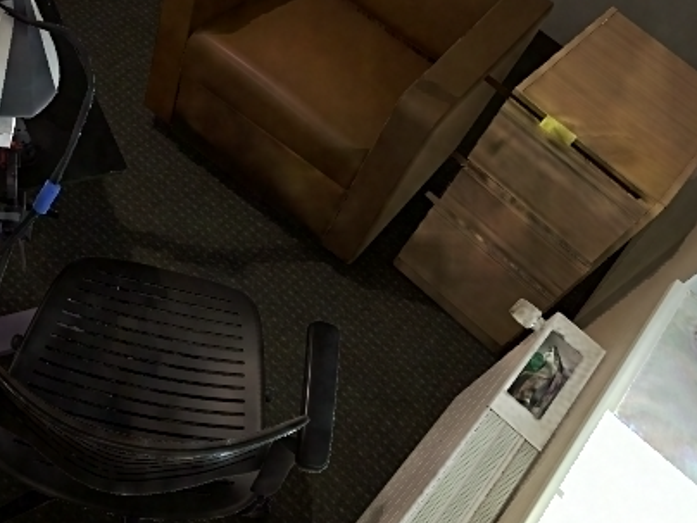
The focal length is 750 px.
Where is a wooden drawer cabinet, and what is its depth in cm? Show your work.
Location: (630, 168)
Endpoints: (492, 120), (628, 239)
Size in pixels = √((628 − 492)² + (239 − 120)²) = 181 px
Real size ≈ 40.3 cm
Depth = focal length × real size ÷ size in pixels = 750 × 40.3 ÷ 181 = 167.0 cm
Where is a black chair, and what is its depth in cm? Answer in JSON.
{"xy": [87, 447], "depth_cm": 108.5}
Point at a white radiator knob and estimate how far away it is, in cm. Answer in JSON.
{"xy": [527, 320], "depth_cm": 152.5}
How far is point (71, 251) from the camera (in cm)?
200.7
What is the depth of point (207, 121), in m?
2.083
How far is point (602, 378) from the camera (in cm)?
138.8
